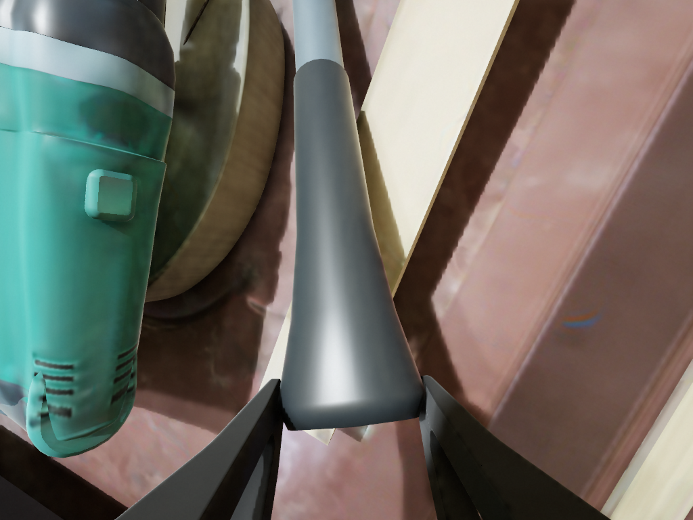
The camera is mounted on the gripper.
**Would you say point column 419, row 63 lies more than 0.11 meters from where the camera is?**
yes

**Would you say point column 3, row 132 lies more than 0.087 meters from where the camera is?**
yes

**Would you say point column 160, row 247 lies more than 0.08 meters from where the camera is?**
yes

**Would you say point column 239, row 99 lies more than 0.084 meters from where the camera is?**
yes

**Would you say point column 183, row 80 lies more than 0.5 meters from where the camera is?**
no

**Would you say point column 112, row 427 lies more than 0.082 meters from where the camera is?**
yes

